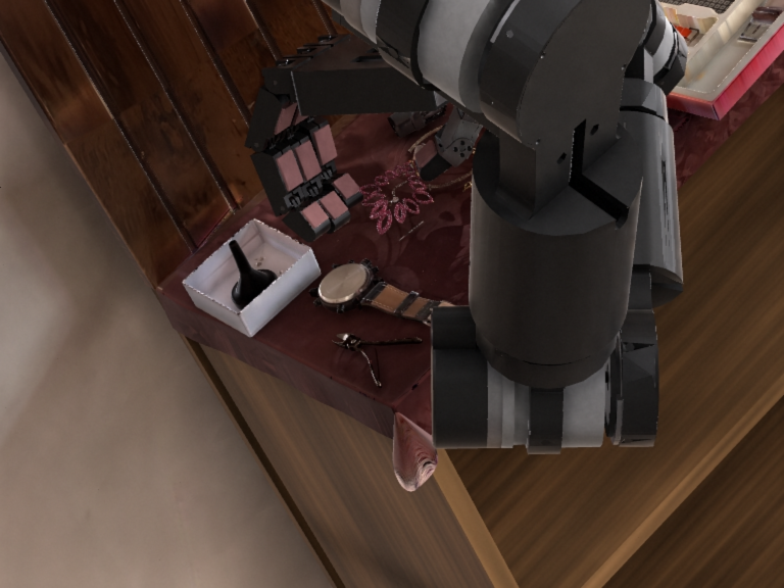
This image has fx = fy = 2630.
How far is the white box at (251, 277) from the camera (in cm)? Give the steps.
True size ≈ 9.7 cm
Endpoints: (210, 315), (294, 238)
Size in the image = √((294 - 210)² + (315 - 238)²) = 114 px
Depth = focal length × true size / size in the image = 2630 × 9.7 / 114 = 223.8 cm
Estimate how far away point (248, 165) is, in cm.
233.8
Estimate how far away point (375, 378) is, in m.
2.098
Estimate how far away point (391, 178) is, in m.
2.233
